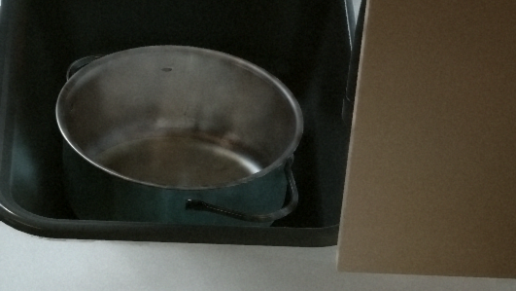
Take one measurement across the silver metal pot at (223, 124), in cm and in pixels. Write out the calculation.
Actual span ≈ 11.6 cm
Opposite edges: (59, 130), (301, 138)
Span in pixels = √((301 − 59)² + (138 − 130)²) = 242 px
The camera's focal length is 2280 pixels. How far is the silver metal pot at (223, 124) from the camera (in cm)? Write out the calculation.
Distance from the camera = focal length × actual span / span in pixels = 2280 × 11.6 / 242 = 109.3 cm
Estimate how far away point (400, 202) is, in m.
0.982
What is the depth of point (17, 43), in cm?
112.3
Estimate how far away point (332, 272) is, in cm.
100.1
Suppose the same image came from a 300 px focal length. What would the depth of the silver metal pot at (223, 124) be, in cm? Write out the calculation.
Distance from the camera = focal length × actual span / span in pixels = 300 × 11.6 / 242 = 14.4 cm
